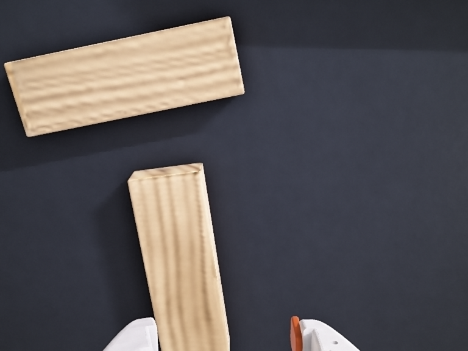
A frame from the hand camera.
Distance from the jaw tips to the wooden block @ (177,218) along the approach axis? In metres, please.
=> 0.03
In which direction and by how much should the end effector translate sideways to align with the wooden block @ (177,218)? In metres, please. Use signs: + is left.
=> 0.02
Is the spot at pixel (461,308) inside 0.14m of the manipulator's finger tips? True or false?
=> True
Forward distance along the approach axis, fingertips to the spot at pixel (113,148)? In metres, please.
=> 0.04
